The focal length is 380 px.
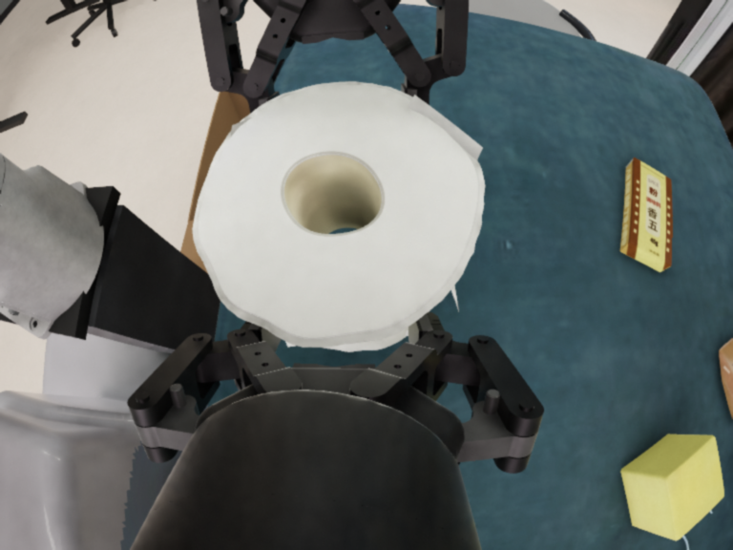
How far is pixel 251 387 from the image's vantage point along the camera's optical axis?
120 millimetres

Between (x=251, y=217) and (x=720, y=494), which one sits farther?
(x=720, y=494)

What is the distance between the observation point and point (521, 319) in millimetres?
315

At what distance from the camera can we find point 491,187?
35.5 centimetres

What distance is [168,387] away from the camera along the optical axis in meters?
0.11

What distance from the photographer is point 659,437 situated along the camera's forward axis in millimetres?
275

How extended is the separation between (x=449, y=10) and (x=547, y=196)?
25.5 cm

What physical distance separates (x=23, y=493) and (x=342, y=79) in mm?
595

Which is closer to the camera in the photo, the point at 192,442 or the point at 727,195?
the point at 192,442

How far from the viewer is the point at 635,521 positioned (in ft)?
0.79

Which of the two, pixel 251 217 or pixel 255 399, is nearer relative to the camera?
pixel 255 399

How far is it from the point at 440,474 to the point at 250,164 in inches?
5.76

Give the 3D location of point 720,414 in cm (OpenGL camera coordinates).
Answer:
(40.7, -16.1, -27.5)

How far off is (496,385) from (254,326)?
109 mm

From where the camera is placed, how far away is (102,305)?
33.2 centimetres

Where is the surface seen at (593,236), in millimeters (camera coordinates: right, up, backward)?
(234, 40, -339)

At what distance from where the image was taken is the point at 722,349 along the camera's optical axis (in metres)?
0.29
